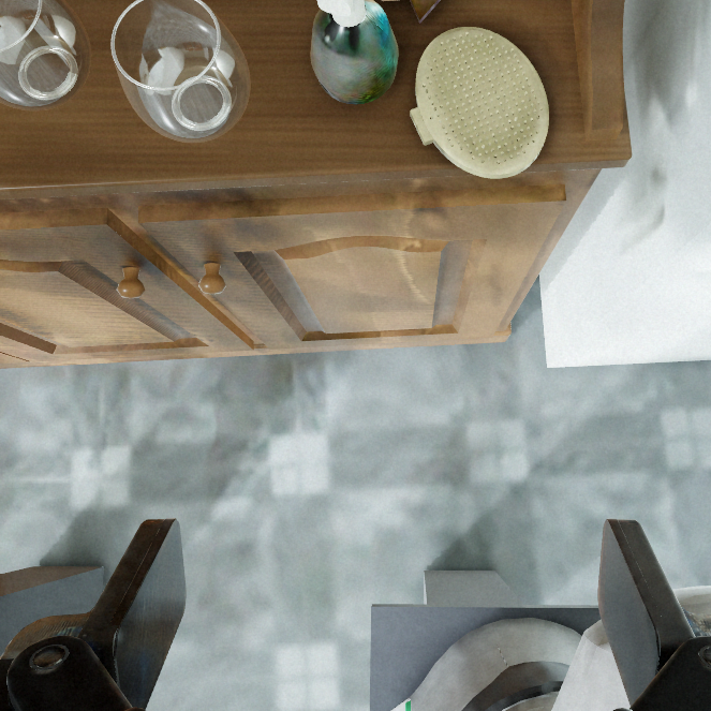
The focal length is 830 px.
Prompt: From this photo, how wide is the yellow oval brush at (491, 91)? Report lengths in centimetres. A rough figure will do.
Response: 11

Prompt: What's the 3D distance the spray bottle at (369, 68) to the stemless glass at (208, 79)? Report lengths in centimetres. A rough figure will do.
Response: 11

